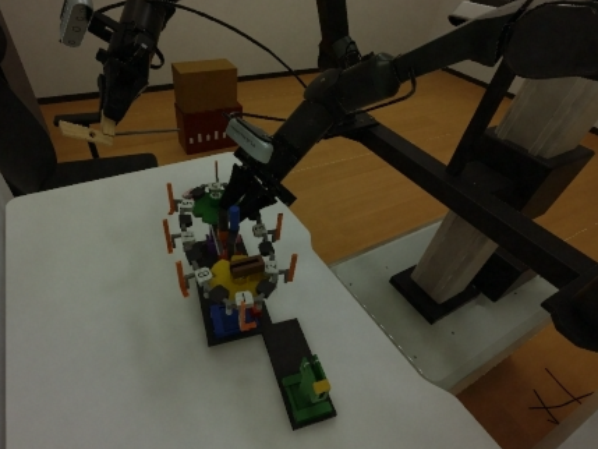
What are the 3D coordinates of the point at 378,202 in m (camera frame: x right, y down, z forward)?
(0.479, -0.134, 2.151)

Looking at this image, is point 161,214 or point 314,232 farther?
point 314,232

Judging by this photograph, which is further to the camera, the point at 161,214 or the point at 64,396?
the point at 161,214

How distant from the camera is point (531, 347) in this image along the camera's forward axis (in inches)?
60.09

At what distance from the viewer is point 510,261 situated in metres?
1.060

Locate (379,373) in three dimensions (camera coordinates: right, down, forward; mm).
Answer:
(126, 241, 555)

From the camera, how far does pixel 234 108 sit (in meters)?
2.231

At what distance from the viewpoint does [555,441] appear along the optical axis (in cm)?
90.2

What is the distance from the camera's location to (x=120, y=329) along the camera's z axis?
53.3 centimetres

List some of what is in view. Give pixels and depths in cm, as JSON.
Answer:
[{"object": "carton", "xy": [204, 95], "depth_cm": 206.3}, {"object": "green post", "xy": [305, 392], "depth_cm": 46.3}, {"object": "chain", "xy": [239, 300], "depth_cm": 41.9}, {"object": "drive wheel", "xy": [222, 275], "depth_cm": 45.6}]

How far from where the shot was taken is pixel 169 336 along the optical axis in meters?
0.538

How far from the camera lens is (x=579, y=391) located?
4.633ft

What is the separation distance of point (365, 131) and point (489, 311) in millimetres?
707

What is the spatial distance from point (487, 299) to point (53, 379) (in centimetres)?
118.5

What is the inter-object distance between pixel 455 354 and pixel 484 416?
502 millimetres

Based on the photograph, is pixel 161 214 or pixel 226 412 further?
pixel 161 214

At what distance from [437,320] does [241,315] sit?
2.657 feet

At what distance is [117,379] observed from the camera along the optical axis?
47.6 cm
